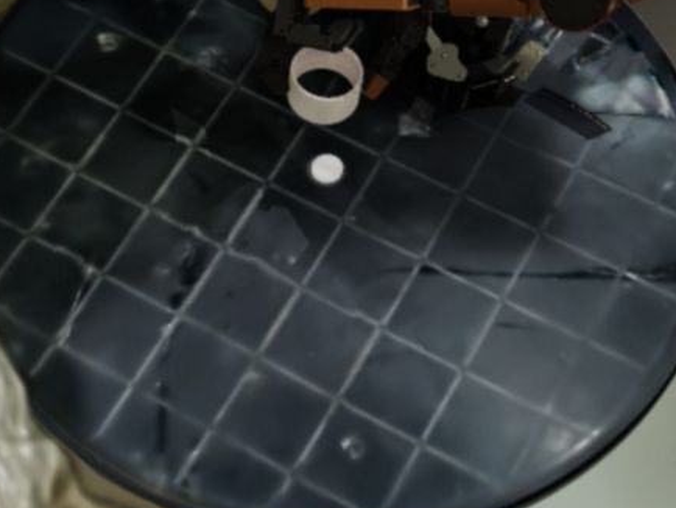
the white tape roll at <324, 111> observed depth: 1.79 metres.
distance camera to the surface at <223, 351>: 1.70 metres.
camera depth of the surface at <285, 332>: 1.72 metres.
